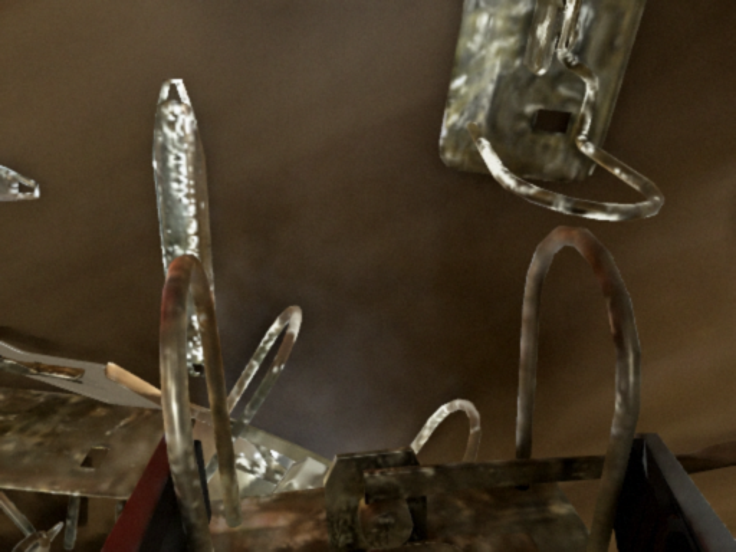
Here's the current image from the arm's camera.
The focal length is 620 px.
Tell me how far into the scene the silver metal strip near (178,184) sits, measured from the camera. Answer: Roughly 8.5 inches.
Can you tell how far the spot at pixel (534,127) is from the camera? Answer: Roughly 8.2 inches.
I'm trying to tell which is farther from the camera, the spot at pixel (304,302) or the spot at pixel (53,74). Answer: I think the spot at pixel (304,302).
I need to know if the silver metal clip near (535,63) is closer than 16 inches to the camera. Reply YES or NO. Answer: YES.
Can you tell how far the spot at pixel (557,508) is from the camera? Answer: 5.8 inches, roughly.
